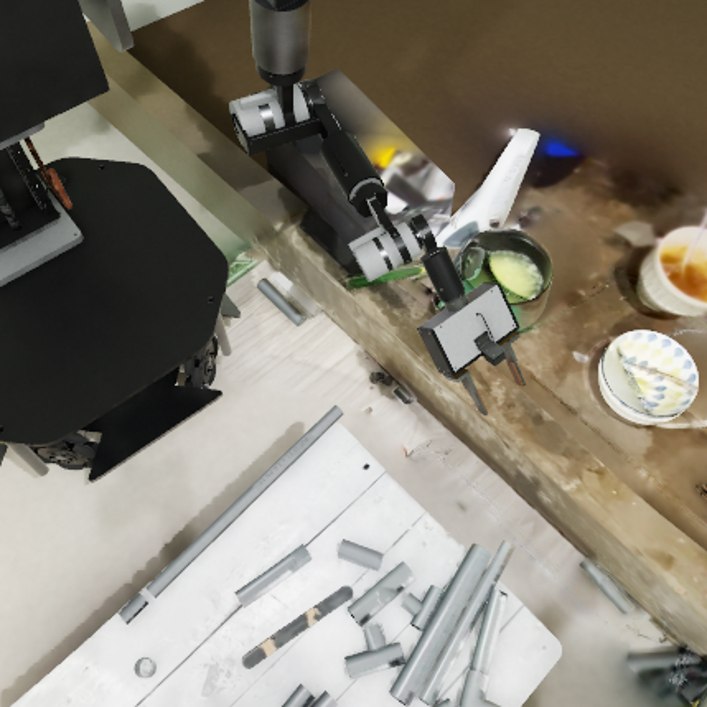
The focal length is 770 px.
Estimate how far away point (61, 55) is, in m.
0.865
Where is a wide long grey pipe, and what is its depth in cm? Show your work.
Pixel: (477, 557)
Edge pixels: (398, 700), (484, 547)
Apparent size = √((484 - 398)² + (700 - 547)²) = 176 px
True size ≈ 23.6 cm
Depth = focal length · true size / apparent size = 770 · 23.6 / 176 = 103.2 cm
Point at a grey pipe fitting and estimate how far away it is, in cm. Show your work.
Pixel: (399, 584)
Edge pixels: (352, 619), (410, 569)
Apparent size = √((410 - 352)² + (619 - 569)²) = 77 px
True size ≈ 10.4 cm
Depth = focal length · true size / apparent size = 770 · 10.4 / 77 = 104.0 cm
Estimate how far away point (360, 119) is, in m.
1.587
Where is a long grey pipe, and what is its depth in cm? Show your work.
Pixel: (203, 541)
Edge pixels: (150, 593), (340, 409)
Apparent size = √((340 - 150)² + (593 - 409)²) = 264 px
True size ≈ 38.5 cm
Depth = focal length · true size / apparent size = 770 · 38.5 / 264 = 112.3 cm
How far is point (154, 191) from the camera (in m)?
1.448
